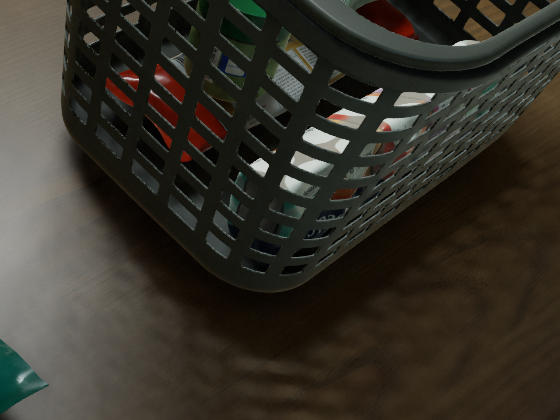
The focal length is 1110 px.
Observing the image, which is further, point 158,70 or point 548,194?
point 548,194

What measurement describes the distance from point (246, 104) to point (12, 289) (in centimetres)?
20.4

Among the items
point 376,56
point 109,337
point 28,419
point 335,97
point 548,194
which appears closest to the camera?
point 376,56

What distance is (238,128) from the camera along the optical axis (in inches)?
24.48

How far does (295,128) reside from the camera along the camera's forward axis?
0.590m

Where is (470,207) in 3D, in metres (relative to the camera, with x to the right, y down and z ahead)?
(0.150, -0.002, 0.879)

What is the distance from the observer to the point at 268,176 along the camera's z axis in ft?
2.059

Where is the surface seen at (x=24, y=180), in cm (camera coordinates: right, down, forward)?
(-17.3, -2.0, 75.3)

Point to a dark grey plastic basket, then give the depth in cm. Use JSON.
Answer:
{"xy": [150, 169], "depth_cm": 70.6}

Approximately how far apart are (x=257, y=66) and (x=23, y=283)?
226 millimetres

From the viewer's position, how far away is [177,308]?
0.727 metres

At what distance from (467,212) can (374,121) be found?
0.321 meters

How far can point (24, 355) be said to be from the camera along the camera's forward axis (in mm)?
669

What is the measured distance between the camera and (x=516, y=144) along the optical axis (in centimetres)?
94.7

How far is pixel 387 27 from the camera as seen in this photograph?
89.5 centimetres

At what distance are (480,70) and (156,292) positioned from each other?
11.46 inches

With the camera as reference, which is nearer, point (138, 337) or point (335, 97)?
point (335, 97)

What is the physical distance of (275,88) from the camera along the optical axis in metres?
0.583
